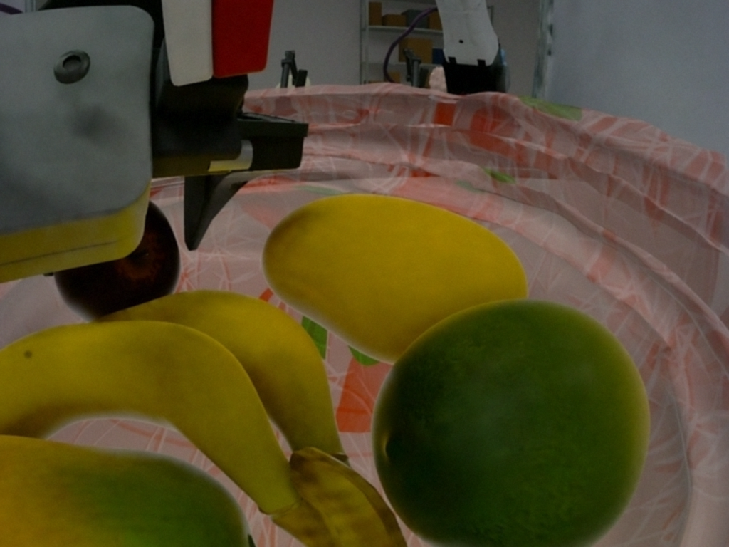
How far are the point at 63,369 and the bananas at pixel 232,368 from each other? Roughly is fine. ~6 centimetres
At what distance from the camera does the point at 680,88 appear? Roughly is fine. ~34 centimetres
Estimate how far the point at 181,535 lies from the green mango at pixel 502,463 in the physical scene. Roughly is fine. ~6 centimetres
